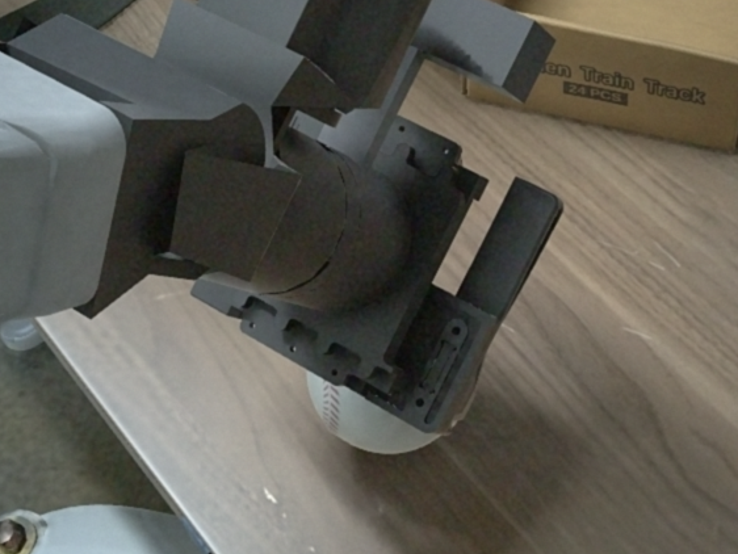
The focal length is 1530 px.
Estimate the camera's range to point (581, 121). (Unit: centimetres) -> I'd say 77.6 centimeters.
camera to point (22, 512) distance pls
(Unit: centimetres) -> It's roughly 125.6 centimeters from the lens.
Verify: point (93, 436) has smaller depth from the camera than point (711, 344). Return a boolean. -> False
